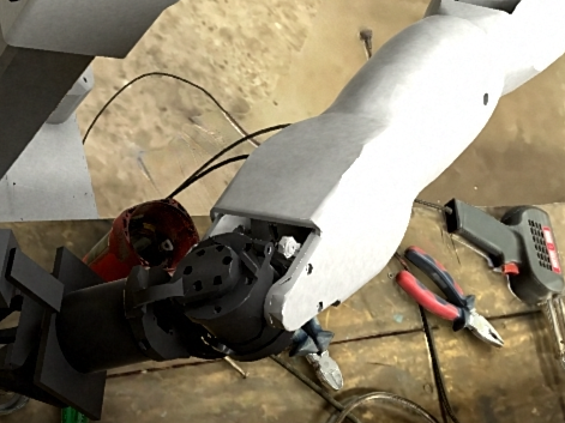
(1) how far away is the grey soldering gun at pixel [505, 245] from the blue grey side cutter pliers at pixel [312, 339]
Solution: Roughly 347 millimetres.
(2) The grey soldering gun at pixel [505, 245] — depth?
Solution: Roughly 1155 millimetres.
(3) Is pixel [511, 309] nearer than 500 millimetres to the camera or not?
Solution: No.
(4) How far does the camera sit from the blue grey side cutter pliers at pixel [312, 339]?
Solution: Roughly 929 millimetres.
